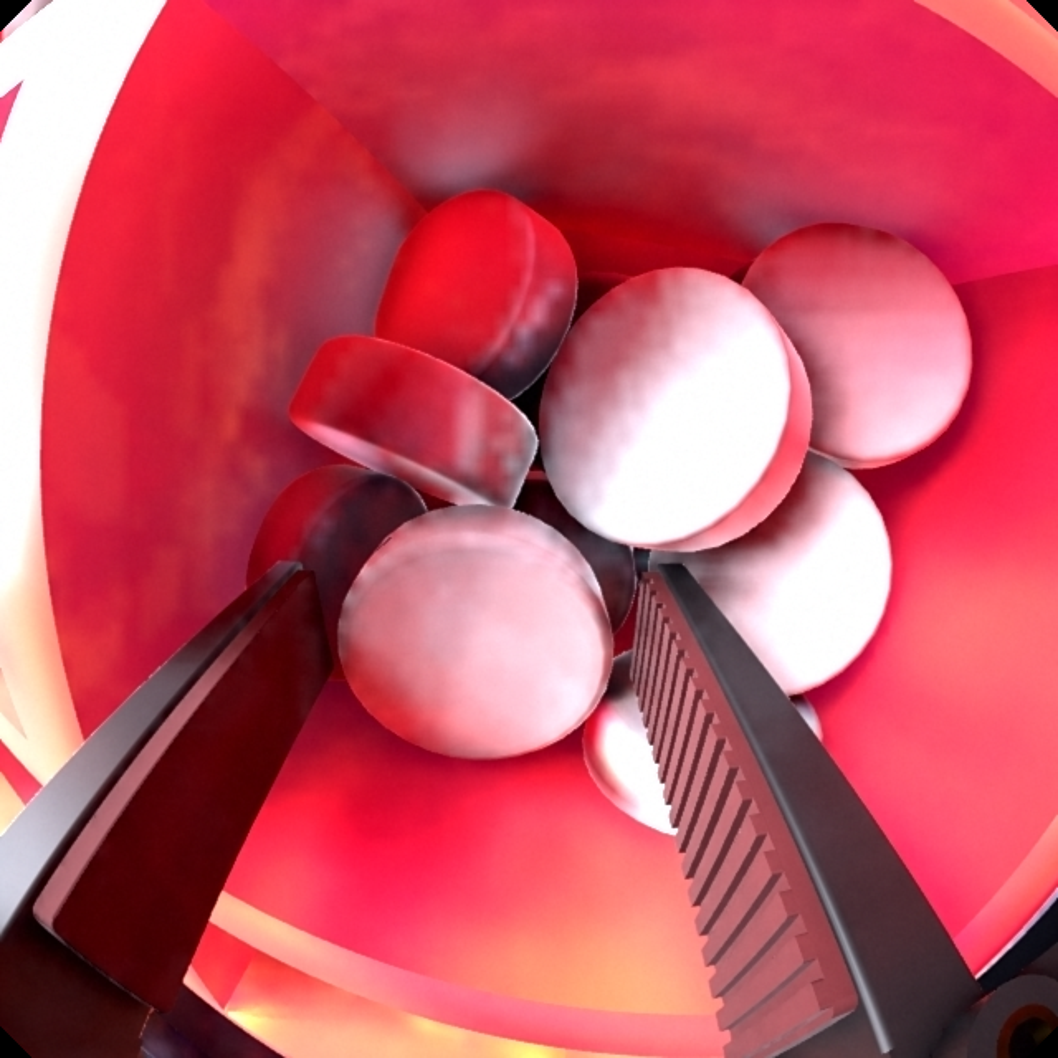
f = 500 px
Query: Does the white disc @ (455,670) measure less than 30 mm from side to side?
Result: no
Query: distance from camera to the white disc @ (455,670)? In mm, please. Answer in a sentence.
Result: From where the picture was taken, the white disc @ (455,670) is about 83 mm away.
